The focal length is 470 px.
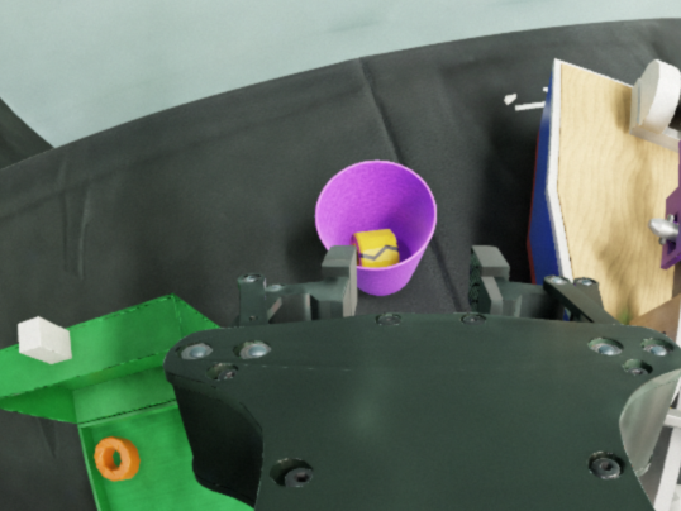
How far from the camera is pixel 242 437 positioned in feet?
0.217

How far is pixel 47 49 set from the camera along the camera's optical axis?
1.865ft

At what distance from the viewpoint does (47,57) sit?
1.909 feet

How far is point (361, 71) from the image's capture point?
0.382m

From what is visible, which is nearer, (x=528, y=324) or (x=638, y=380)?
(x=638, y=380)

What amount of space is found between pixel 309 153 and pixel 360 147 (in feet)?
0.129

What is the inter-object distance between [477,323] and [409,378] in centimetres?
2.4

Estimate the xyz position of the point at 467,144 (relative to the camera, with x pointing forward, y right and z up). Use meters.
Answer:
(0.343, 0.097, 0.085)

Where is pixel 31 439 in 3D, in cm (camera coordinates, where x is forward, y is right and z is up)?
(29.7, -24.5, -14.8)

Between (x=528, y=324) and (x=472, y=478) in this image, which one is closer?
(x=472, y=478)

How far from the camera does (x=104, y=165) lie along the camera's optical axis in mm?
376

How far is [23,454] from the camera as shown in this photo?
0.961ft

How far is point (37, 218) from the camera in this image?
0.366 m

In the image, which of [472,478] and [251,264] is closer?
[472,478]

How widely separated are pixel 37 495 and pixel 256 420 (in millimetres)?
358

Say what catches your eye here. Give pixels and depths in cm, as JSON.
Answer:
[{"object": "short spool", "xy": [133, 464], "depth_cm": 27.3}]

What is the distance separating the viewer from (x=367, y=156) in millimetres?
348

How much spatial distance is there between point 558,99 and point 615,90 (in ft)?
0.143
